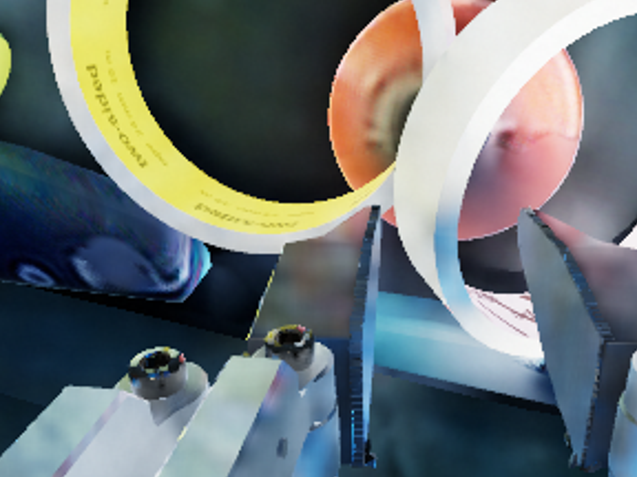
Query: distance the surface at (153,385) and the white tape roll at (465,111)
Give it in centimeters. No need to be exact. Leave out the unit.
Result: 8
Query: Guess how far the surface at (100,345) is from the lens. Give it in centimeters. No need to be exact. Leave out the unit.
Result: 22
Query: Work out how far the surface at (162,160) is from the camera's viewpoint. Give it in centimeters. No need to be exact. Leave out the unit.
Result: 19
Query: Could you estimate how far the white tape roll at (465,111) is from the camera, in centimeters? No need to be exact. Leave out the unit.
Result: 13
Query: how much farther is the surface at (589,230) compared to the surface at (153,385)
Give it in centimeters. No need to be exact. Leave out the unit.
Result: 13
